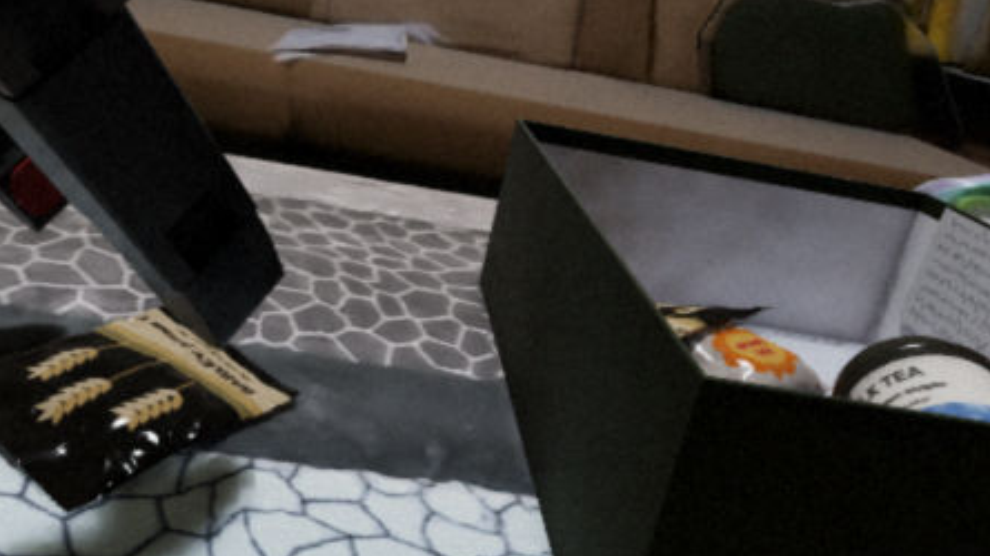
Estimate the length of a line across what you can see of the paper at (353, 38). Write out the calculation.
Real span ~ 20.3 cm
Opposite edges: (289, 32), (406, 44)
Span in the image = sqrt((406 - 289)**2 + (44 - 32)**2) = 118 px
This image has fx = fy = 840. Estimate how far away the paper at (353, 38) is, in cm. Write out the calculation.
Depth = focal length * real span / span in the image = 840 * 20.3 / 118 = 144.5 cm
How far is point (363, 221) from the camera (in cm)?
65.7
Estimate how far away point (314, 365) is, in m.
0.43
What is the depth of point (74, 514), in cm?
30.3
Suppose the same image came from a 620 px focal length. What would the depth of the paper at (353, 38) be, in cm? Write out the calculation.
Depth = focal length * real span / span in the image = 620 * 20.3 / 118 = 106.7 cm
